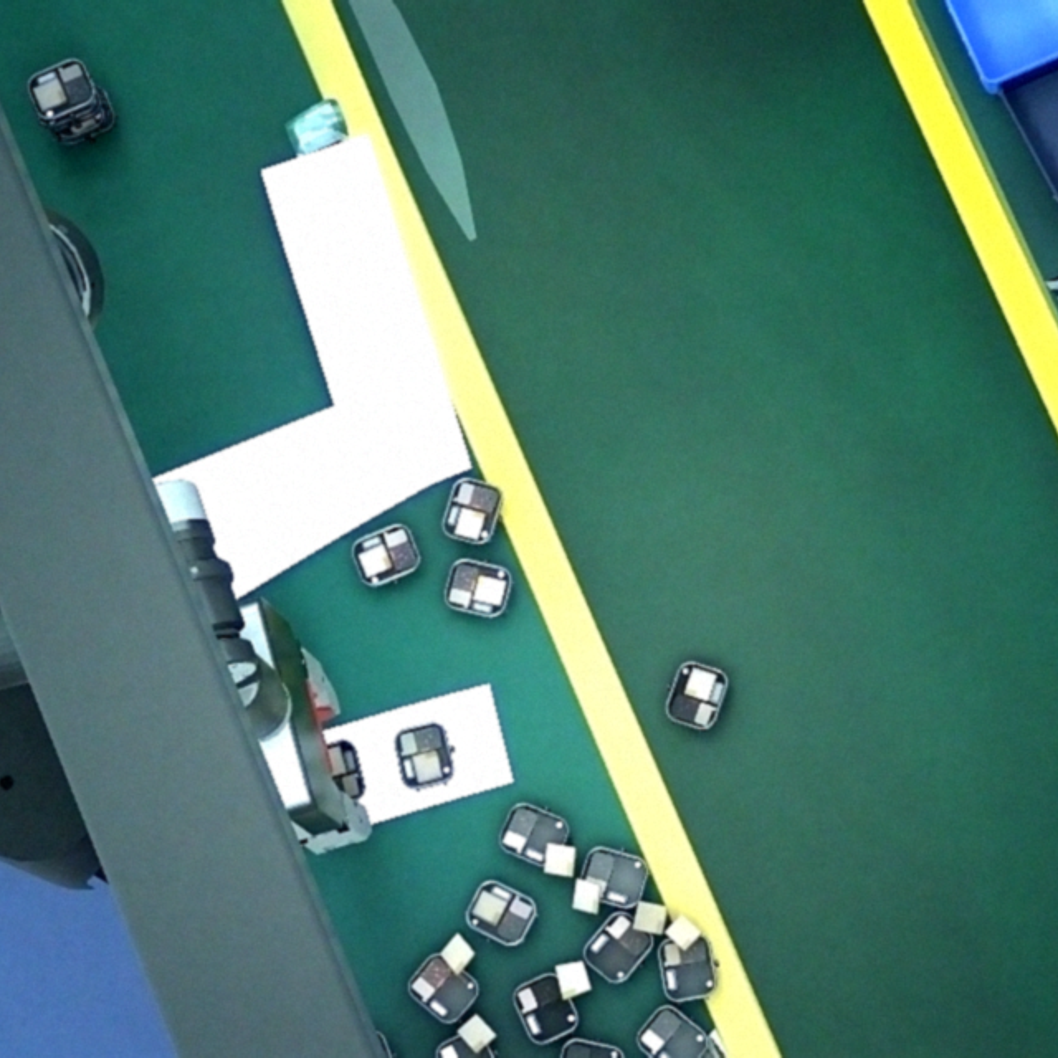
Tell me how wide the white paper sheet at 420,428 is.

0.08 m.

Depth estimate for the white paper sheet at 420,428, please.

3.26 m.

Whats the length of the white paper sheet at 420,428

0.26 m.

